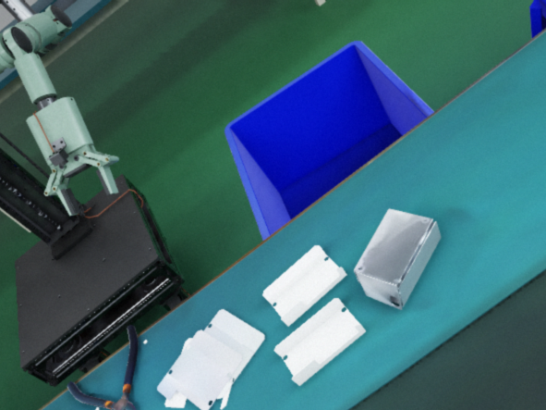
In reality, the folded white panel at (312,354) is 5.2cm wide.
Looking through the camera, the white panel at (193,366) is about 71.4cm away.
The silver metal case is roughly 6.8cm across.
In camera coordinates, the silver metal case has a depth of 61.5cm.
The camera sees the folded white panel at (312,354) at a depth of 63.4cm.
